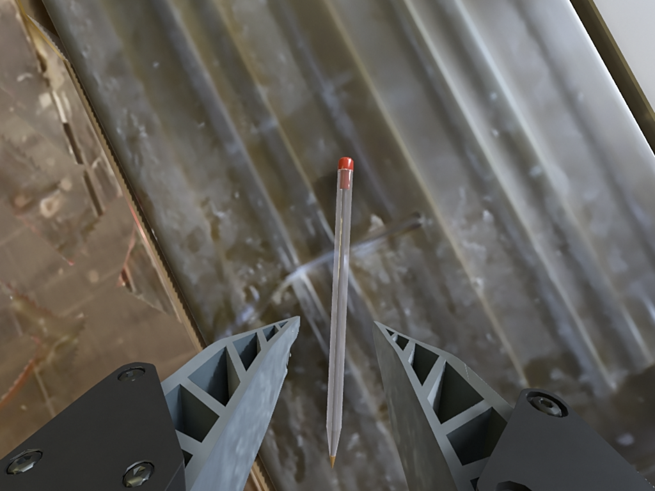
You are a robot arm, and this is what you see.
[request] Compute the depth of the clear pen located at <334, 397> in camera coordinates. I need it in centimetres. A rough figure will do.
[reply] 12
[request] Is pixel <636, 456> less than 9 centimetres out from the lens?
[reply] No
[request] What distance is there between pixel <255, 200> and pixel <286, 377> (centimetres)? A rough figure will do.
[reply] 9
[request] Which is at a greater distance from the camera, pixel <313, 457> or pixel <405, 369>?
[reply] pixel <313, 457>
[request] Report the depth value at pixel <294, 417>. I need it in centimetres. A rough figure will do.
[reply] 13
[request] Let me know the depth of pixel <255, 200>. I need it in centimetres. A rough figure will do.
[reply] 13
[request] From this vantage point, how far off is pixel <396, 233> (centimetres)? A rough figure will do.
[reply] 13
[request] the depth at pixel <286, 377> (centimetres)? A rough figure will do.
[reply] 13
